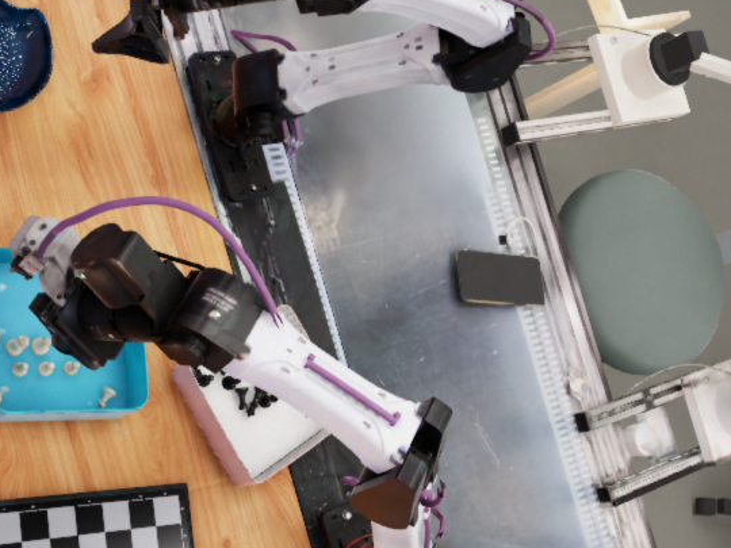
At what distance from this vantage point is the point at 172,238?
53.72 inches

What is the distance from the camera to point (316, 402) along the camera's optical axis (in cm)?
97.4

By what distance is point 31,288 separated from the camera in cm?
123.6

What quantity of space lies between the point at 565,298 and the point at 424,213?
291 mm

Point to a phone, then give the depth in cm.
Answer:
[492, 269], 164.6 cm

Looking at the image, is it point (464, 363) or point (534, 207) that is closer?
point (464, 363)

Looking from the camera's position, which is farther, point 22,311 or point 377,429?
point 22,311

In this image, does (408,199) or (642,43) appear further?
(642,43)

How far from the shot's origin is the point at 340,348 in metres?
1.47

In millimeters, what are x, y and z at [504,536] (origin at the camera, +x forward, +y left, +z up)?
(1551, -197, -373)

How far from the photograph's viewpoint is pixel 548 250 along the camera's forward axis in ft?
5.76

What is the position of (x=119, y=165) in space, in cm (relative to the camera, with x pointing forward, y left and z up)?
(134.7, 30.3, 13.3)

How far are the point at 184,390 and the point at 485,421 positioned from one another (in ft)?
1.59

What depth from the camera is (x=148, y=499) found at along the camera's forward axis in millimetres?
1240

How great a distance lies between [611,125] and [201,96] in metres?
0.76

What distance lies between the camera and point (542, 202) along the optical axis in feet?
5.79

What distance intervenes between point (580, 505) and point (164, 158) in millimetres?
803

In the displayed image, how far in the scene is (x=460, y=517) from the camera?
1.51 m
